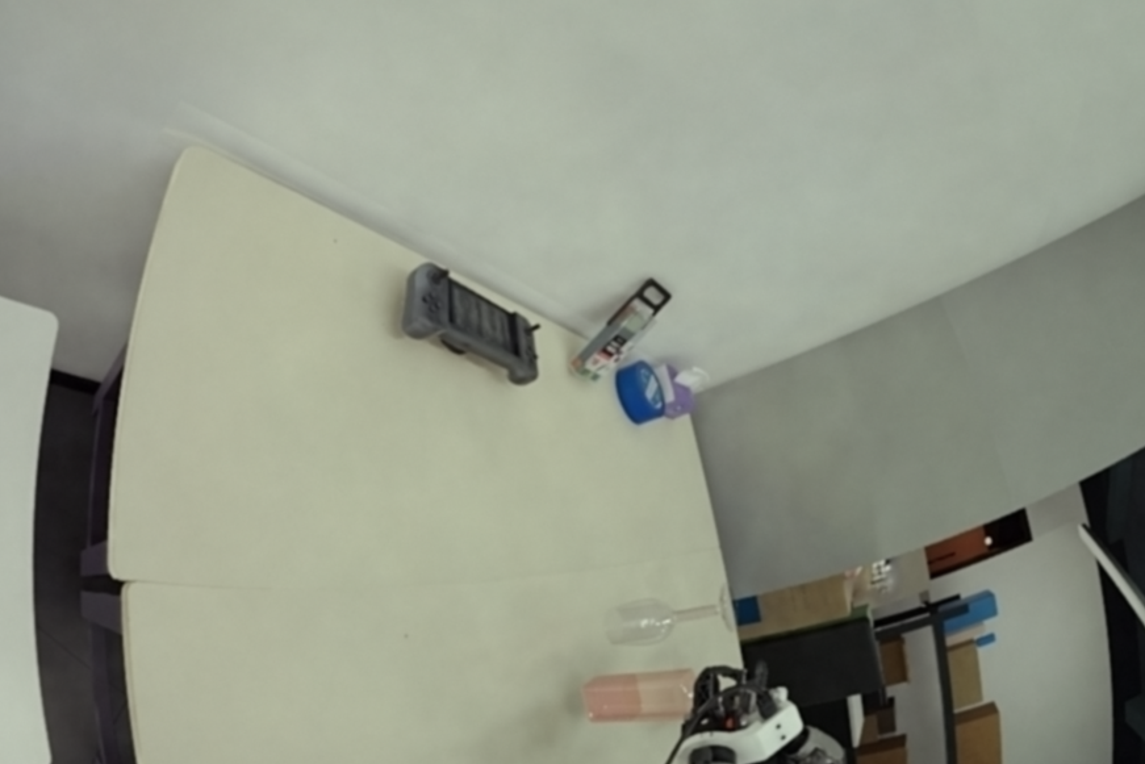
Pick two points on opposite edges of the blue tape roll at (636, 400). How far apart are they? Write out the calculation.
Physical span: about 11.6 cm
Edge pixels: (629, 364), (650, 421)
Apparent span = sqrt((650 - 629)^2 + (421 - 364)^2) = 61 px
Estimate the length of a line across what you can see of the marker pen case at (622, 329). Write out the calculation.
Physical span: about 20.1 cm
Edge pixels: (577, 376), (665, 287)
Apparent span = sqrt((665 - 577)^2 + (376 - 287)^2) = 125 px
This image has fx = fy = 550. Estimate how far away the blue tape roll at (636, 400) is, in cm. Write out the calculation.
Depth = focal length * physical span / apparent span = 550 * 11.6 / 61 = 104.6 cm
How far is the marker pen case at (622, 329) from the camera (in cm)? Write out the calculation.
Depth = focal length * physical span / apparent span = 550 * 20.1 / 125 = 88.4 cm
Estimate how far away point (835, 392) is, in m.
1.171
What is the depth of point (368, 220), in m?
0.620
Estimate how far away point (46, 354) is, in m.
0.397
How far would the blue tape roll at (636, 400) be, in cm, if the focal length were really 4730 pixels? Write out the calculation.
Depth = focal length * physical span / apparent span = 4730 * 11.6 / 61 = 899.5 cm
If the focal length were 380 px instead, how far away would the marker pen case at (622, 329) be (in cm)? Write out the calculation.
Depth = focal length * physical span / apparent span = 380 * 20.1 / 125 = 61.1 cm
